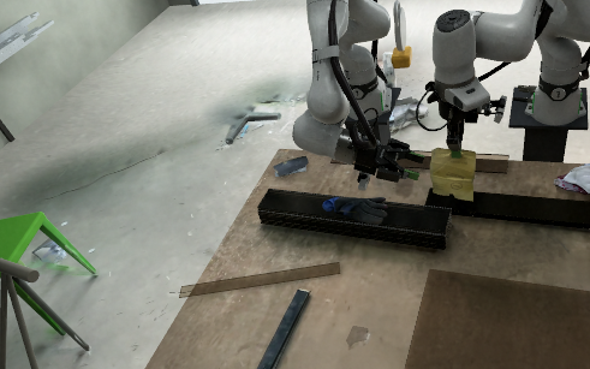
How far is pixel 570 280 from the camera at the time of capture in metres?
1.195

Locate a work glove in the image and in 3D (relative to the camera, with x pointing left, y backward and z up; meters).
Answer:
(356, 208), at (-0.177, -1.447, -0.069)

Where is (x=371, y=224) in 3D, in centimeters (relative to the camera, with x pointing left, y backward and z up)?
(-21.6, -140.3, -11.1)

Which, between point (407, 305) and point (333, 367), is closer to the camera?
point (333, 367)

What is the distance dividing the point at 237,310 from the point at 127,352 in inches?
48.18

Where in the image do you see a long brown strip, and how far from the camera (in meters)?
(274, 275), 1.431 meters

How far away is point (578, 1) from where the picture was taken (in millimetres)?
1342

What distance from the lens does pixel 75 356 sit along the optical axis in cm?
240.5

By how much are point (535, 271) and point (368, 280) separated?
16.81 inches

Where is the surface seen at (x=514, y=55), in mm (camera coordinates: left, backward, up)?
(-455, -1031, 266)

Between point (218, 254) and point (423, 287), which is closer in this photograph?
point (423, 287)

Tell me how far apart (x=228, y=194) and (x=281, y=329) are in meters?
1.842

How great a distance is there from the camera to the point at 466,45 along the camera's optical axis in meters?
1.019

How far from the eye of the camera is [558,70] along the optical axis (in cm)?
150.7

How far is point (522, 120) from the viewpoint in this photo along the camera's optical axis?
5.473 feet

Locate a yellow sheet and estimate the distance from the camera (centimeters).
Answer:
(453,171), 126.4 centimeters

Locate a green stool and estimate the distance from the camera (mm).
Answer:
(13, 243), 2383 mm

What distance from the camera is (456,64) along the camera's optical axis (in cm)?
104.0

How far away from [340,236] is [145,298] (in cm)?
146.1

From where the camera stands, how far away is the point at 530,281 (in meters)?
1.220

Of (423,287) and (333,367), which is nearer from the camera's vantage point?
(333,367)
